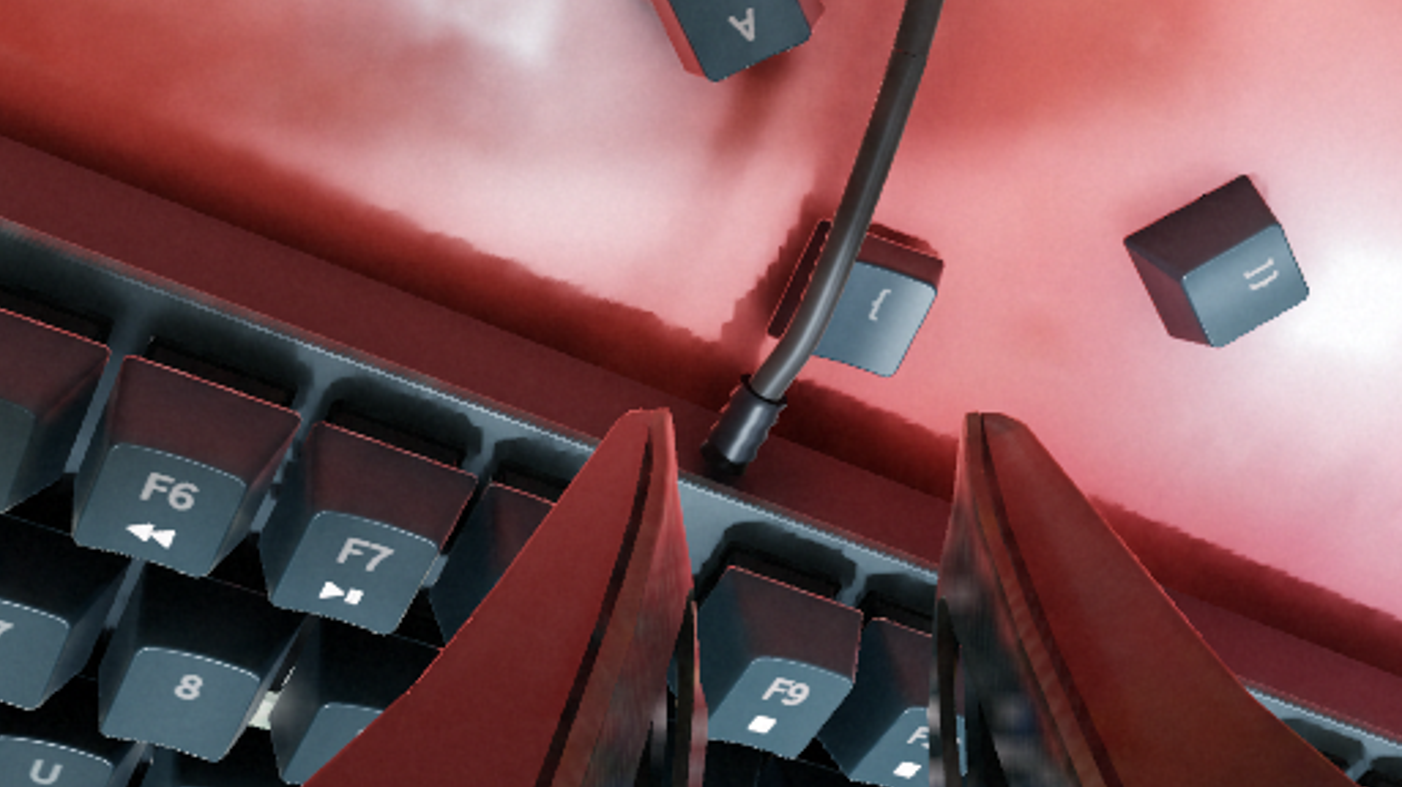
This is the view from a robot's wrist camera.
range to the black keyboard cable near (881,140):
6.1 inches
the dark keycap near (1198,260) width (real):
0.8 inches
